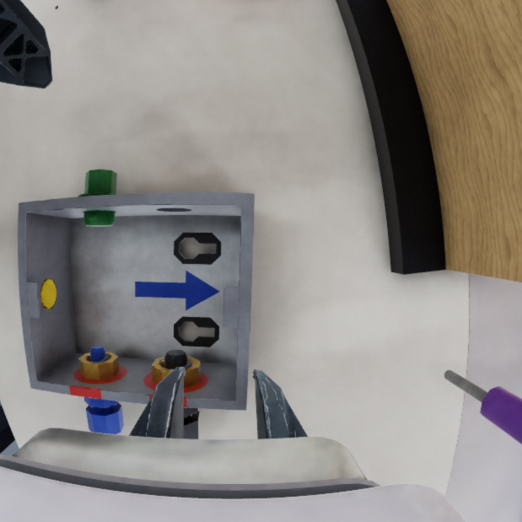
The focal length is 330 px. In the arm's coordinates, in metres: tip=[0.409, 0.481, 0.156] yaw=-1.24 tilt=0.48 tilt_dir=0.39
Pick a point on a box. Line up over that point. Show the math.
Box: pixel (143, 269)
Where the gripper would land: (225, 328)
Error right in the image ≈ -0.052 m
Error up in the image ≈ 0.038 m
Image right, in the arm's axes = (cos(yaw), sin(yaw)) = (cos(-1.24), sin(-1.24)) = (0.325, -0.946)
Image up, in the arm's axes = (-sin(yaw), cos(yaw)) = (0.946, 0.325)
Move = error right * image right + error up * image up = -0.052 * (0.325, -0.946) + 0.038 * (0.946, 0.325) = (0.019, 0.062) m
New position = tip + move = (0.409, 0.481) + (0.019, 0.062) = (0.428, 0.543) m
Distance to move = sqrt(0.019^2 + 0.062^2) = 0.065 m
Lined up to begin with (within 0.02 m)? 0.065 >= 0.02, so no
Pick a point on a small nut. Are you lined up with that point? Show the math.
Small nut: pixel (104, 368)
Where the gripper would land: (225, 328)
Error right in the image ≈ -0.069 m
Error up in the image ≈ -0.016 m
Image right, in the arm's axes = (cos(yaw), sin(yaw)) = (cos(-1.24), sin(-1.24)) = (0.325, -0.946)
Image up, in the arm's axes = (-sin(yaw), cos(yaw)) = (0.946, 0.325)
Move = error right * image right + error up * image up = -0.069 * (0.325, -0.946) + (-0.016) * (0.946, 0.325) = (-0.038, 0.060) m
New position = tip + move = (0.409, 0.481) + (-0.038, 0.060) = (0.371, 0.541) m
Distance to move = sqrt((-0.038)^2 + 0.060^2) = 0.071 m
Lined up (within 0.02 m)? 0.071 >= 0.02, so no
